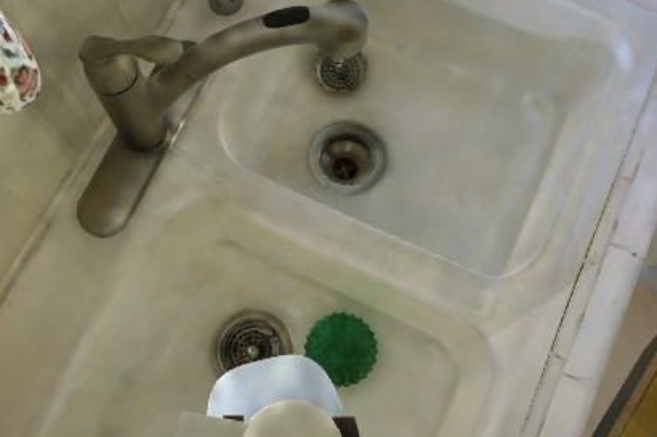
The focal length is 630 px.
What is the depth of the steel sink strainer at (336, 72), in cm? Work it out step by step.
True size ≈ 8.5 cm
Opposite edges: (312, 73), (368, 71)
Size in the image = √((368 - 312)² + (73 - 71)²) = 56 px
Distance from the camera = focal length · true size / size in the image = 630 · 8.5 / 56 = 95.6 cm
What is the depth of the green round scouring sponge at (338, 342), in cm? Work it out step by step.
True size ≈ 9.4 cm
Opposite edges: (317, 321), (369, 372)
Size in the image = √((369 - 317)² + (372 - 321)²) = 73 px
Distance from the camera = focal length · true size / size in the image = 630 · 9.4 / 73 = 81.1 cm
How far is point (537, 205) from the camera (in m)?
0.845
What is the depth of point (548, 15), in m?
0.817
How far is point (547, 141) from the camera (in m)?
0.925
